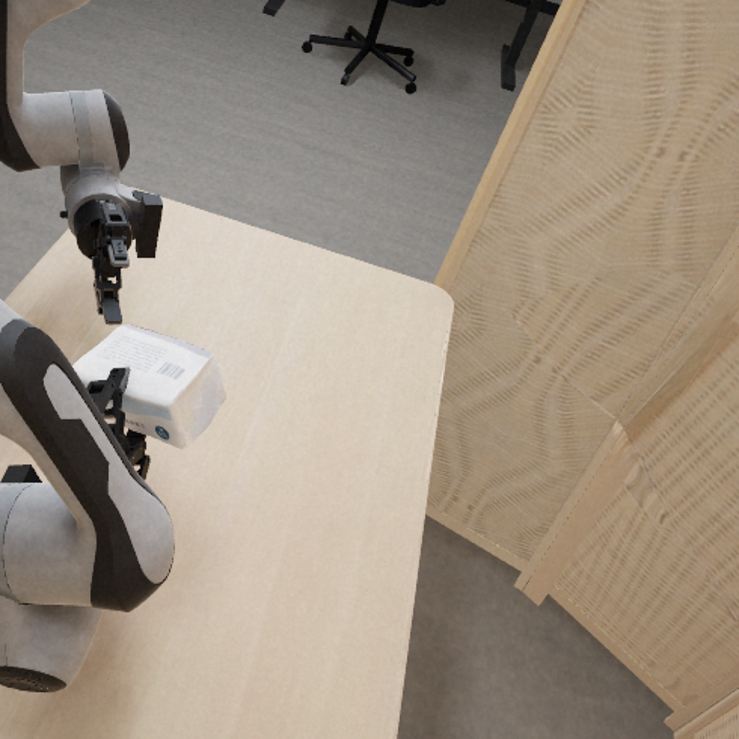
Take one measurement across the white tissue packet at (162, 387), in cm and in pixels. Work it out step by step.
True span ≈ 16.9 cm
Opposite edges: (82, 356), (218, 409)
Span in the image = √((218 − 82)² + (409 − 356)²) = 146 px
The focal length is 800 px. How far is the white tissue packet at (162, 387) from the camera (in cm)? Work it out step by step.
Depth = focal length × true span ÷ span in the image = 800 × 16.9 ÷ 146 = 92.6 cm
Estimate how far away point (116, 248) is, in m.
0.973
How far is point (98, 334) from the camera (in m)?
1.216
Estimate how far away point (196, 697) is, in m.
0.847
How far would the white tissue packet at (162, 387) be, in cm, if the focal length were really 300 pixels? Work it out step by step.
Depth = focal length × true span ÷ span in the image = 300 × 16.9 ÷ 146 = 34.7 cm
